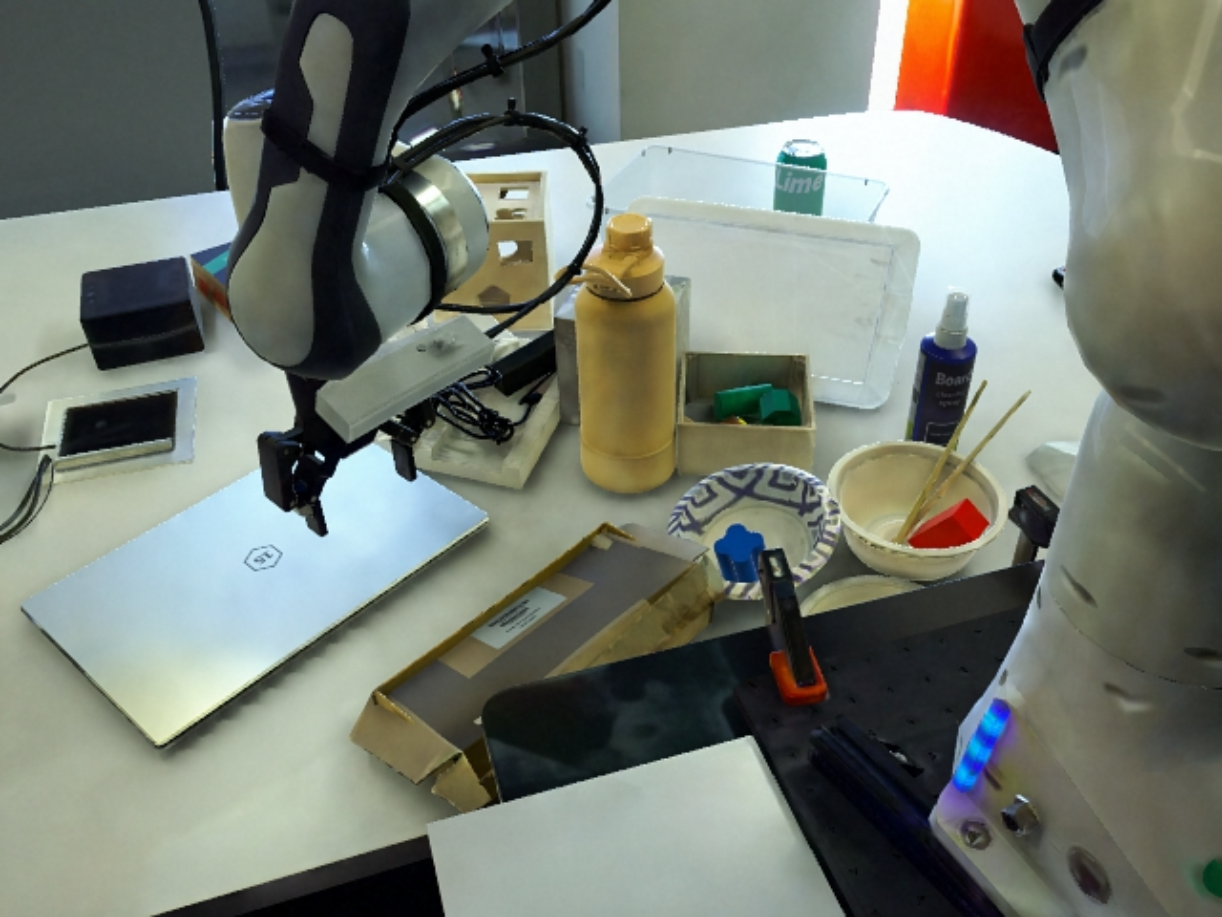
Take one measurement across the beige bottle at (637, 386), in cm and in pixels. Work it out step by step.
Real size ≈ 8.9 cm
Endpoints: (579, 386), (675, 386)
Size in pixels = 675 - 579 = 96 px
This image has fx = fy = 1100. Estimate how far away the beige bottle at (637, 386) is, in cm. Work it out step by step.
Depth = focal length * real size / size in pixels = 1100 * 8.9 / 96 = 102.0 cm
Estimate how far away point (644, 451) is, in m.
1.03
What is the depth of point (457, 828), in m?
0.60
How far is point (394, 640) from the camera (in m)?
0.92
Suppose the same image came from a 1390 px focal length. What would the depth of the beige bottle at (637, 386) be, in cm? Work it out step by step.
Depth = focal length * real size / size in pixels = 1390 * 8.9 / 96 = 128.9 cm
